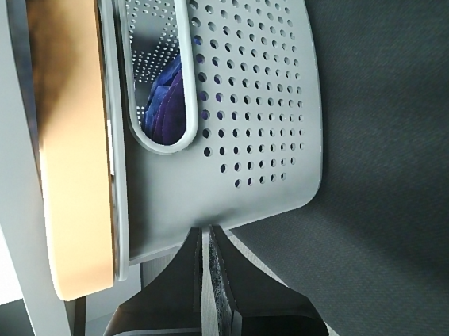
Question: Up or down, in the image from the gripper's camera, to point the fingers at the spot at [416, 147]?
Answer: Up

Question: From the tips of the fingers, how far forward along the approach axis is the spot at [324, 207]? Spell it out.
Answer: Six centimetres

Question: TCP to the spot at [359, 22], side/vertical/depth components? Spell it out.
Answer: Eleven centimetres right / thirteen centimetres up / six centimetres forward

Question: distance from camera to the spot at [416, 147]? Spell it out.
Answer: Thirteen centimetres

Question: Is the spot at [416, 147] rightward of where the gripper currently is?
Answer: Yes

Question: sideways offset the spot at [324, 207] vs gripper
Spell it out.
Answer: Eleven centimetres right

